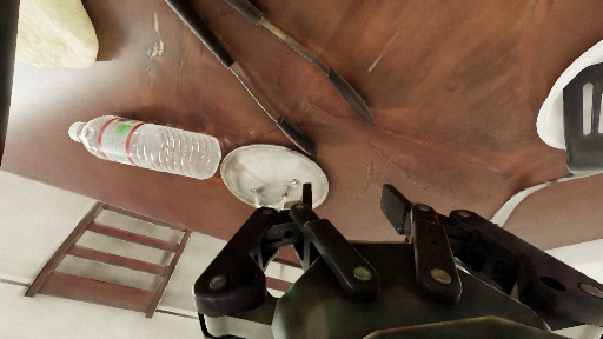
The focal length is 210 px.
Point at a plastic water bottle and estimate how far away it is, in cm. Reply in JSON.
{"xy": [143, 147], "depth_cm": 26.6}
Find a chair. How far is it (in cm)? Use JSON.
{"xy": [117, 299], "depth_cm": 81.0}
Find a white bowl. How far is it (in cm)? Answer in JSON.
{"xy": [547, 118], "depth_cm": 19.8}
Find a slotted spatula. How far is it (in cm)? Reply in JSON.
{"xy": [581, 158], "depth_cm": 20.2}
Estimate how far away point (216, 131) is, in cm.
30.3
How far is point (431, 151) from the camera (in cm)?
28.1
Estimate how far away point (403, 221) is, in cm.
12.9
